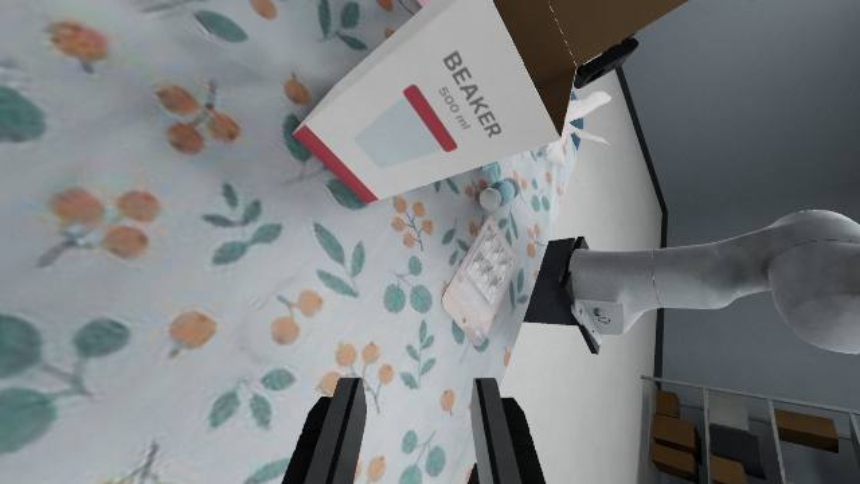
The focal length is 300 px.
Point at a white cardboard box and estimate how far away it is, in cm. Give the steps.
Pixel: (399, 105)
Edges: (295, 137), (667, 13)
Size in the image = sqrt((667 - 295)^2 + (137 - 13)^2) = 392 px
True size ≈ 28.6 cm
Distance = focal length * true size / size in the image = 300 * 28.6 / 392 = 21.9 cm
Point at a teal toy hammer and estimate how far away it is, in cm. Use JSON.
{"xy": [508, 187], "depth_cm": 44.4}
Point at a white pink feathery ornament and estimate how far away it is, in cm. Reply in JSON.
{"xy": [604, 97], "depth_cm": 57.7}
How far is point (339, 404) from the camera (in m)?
0.09
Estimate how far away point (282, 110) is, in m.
0.27
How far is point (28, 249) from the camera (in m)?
0.17
